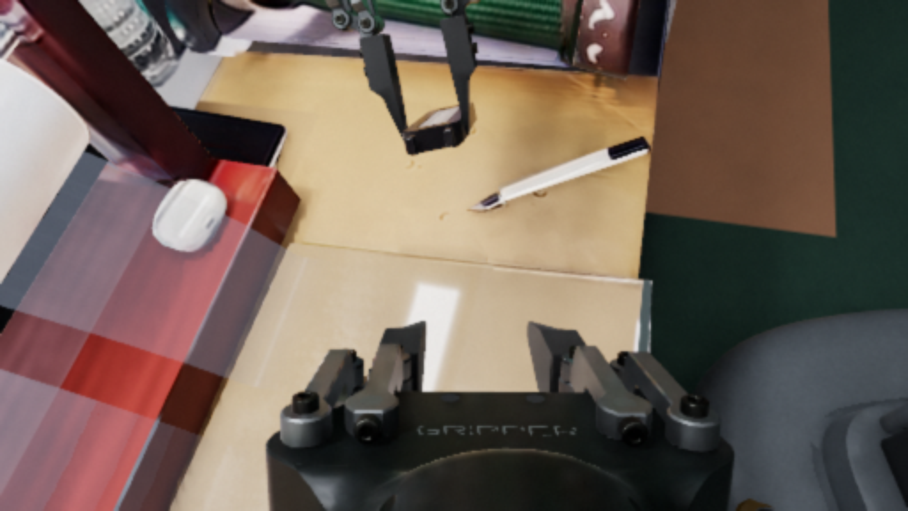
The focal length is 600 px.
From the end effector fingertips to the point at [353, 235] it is 11.1 inches.
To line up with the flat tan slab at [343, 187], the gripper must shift left.
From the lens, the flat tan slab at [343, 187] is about 20.6 inches away.
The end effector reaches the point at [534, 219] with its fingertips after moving 2.2 inches to the right, 0.4 inches up and 9.9 inches forward.
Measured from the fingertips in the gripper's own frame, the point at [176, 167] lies 8.8 inches to the left, 2.0 inches up and 9.6 inches forward.
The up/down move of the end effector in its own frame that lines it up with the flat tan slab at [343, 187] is 1.3 inches up.
